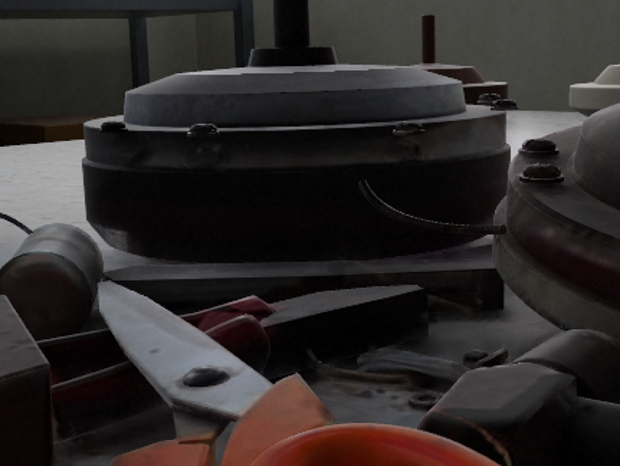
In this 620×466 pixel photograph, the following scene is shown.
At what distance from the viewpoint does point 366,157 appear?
39.9 centimetres

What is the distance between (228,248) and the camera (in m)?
0.405

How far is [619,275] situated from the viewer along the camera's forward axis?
25.3 centimetres

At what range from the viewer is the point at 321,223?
0.398m

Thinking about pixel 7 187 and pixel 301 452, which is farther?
pixel 7 187

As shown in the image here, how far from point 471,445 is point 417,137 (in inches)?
9.44

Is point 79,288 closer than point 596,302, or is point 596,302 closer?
point 596,302

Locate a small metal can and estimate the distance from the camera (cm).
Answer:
(59, 294), 34.0 cm

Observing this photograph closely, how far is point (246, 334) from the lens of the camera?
293 mm

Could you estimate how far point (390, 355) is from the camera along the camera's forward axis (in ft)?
1.012

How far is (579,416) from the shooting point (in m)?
0.203

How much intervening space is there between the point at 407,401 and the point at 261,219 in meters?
0.134

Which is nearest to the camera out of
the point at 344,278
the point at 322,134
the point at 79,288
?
the point at 79,288

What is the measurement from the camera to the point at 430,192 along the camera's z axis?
0.411 m

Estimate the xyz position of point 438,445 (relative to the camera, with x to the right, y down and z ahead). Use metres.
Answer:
(0.020, 0.034, 0.166)

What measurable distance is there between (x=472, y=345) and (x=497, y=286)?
4.5cm

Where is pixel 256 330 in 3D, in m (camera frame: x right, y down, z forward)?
(-0.015, 0.027, 0.295)

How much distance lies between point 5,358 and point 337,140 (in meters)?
0.227
